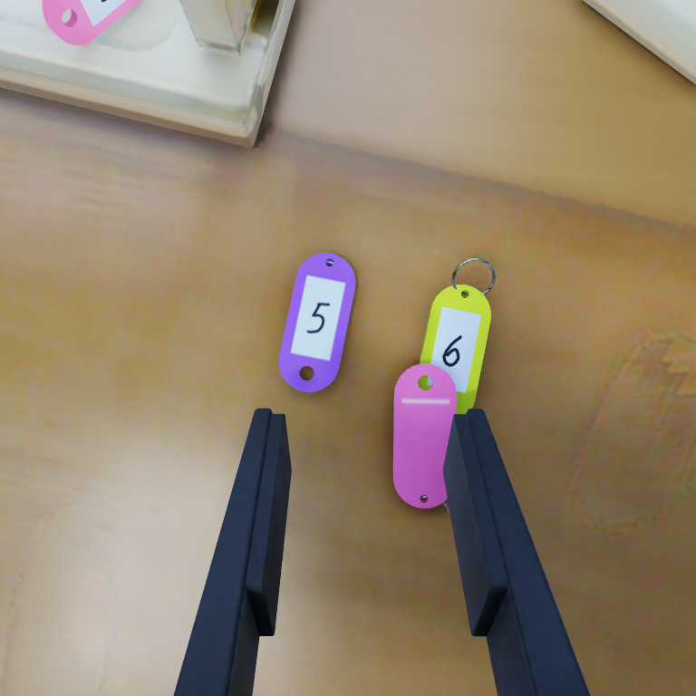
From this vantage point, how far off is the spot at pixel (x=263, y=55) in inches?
6.5 inches
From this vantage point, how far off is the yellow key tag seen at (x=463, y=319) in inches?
6.9 inches
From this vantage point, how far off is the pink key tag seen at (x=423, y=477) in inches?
6.8 inches
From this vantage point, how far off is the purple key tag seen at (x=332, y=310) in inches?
6.9 inches
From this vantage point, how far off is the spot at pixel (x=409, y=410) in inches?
6.7 inches
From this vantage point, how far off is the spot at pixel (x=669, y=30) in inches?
6.8 inches
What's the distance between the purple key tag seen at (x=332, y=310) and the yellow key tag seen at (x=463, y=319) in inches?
1.8 inches
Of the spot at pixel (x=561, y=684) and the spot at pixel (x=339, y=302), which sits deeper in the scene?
The spot at pixel (x=339, y=302)
